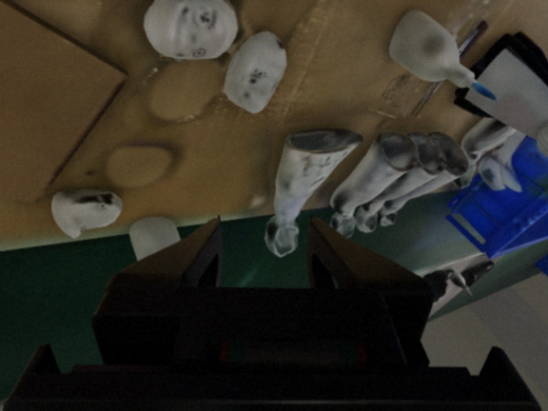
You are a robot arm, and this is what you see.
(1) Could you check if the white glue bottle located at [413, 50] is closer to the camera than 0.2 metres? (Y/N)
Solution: N
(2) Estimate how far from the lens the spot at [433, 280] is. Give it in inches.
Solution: 49.5 inches.
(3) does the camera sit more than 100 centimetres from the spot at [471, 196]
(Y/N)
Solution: N
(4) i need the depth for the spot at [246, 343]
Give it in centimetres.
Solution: It's about 8.0 centimetres away.
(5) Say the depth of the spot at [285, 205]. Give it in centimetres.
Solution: 45.4 centimetres or so.
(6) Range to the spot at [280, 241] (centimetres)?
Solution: Somewhere near 49.0 centimetres.
